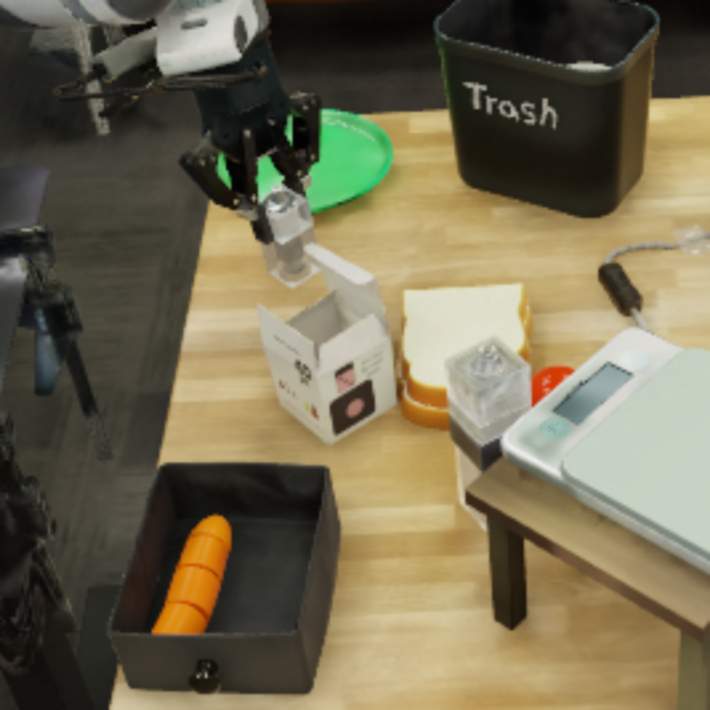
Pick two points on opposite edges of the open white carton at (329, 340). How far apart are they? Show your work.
True size ≈ 10.4 cm
Opposite edges: (266, 358), (388, 325)
Apparent size = √((388 − 266)² + (358 − 325)²) = 126 px
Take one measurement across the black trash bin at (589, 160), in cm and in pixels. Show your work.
True size ≈ 18.9 cm
Opposite edges: (444, 85), (648, 106)
Apparent size = √((648 − 444)² + (106 − 85)²) = 205 px
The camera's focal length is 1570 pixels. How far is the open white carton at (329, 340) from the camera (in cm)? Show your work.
Depth = focal length × true size / apparent size = 1570 × 10.4 / 126 = 129.6 cm
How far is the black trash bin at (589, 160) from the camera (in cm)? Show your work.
Depth = focal length × true size / apparent size = 1570 × 18.9 / 205 = 144.7 cm
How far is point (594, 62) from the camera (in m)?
1.490
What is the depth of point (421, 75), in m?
3.035
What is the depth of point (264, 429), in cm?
130.8
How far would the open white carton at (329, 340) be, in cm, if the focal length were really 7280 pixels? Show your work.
Depth = focal length × true size / apparent size = 7280 × 10.4 / 126 = 600.9 cm
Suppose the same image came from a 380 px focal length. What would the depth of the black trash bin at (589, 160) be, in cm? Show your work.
Depth = focal length × true size / apparent size = 380 × 18.9 / 205 = 35.0 cm
